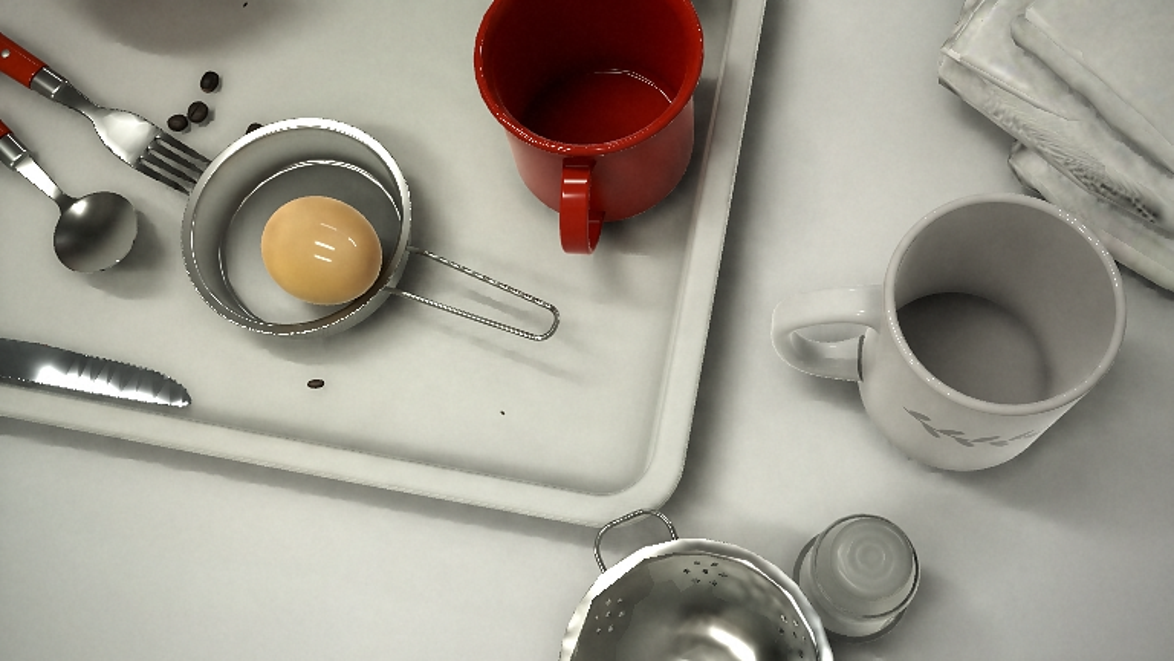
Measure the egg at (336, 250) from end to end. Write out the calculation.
True size ≈ 5.1 cm
Endpoints: (261, 250), (381, 250)
Apparent size = 381 - 261 = 120 px
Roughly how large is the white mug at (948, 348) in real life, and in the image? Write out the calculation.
True size ≈ 11.1 cm
Endpoints: (862, 400), (1108, 252)
Apparent size = sqrt((1108 - 862)^2 + (400 - 252)^2) = 287 px
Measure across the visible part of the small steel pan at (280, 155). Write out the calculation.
True size ≈ 7.8 cm
Endpoints: (369, 314), (370, 136)
Apparent size = sqrt((370 - 369)^2 + (314 - 136)^2) = 178 px
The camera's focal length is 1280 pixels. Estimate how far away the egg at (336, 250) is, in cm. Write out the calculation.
Distance = focal length * true size / apparent size = 1280 * 5.1 / 120 = 54.4 cm
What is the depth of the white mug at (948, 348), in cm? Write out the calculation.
Distance = focal length * true size / apparent size = 1280 * 11.1 / 287 = 49.5 cm
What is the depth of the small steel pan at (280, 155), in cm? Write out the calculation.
Distance = focal length * true size / apparent size = 1280 * 7.8 / 178 = 56.1 cm
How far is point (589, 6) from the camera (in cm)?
54.1
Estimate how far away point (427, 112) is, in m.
0.590
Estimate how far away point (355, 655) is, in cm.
51.9
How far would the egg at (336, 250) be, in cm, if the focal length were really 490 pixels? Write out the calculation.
Distance = focal length * true size / apparent size = 490 * 5.1 / 120 = 20.8 cm
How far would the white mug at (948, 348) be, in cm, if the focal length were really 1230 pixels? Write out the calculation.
Distance = focal length * true size / apparent size = 1230 * 11.1 / 287 = 47.6 cm
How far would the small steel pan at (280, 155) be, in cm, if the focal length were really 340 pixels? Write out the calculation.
Distance = focal length * true size / apparent size = 340 * 7.8 / 178 = 14.9 cm
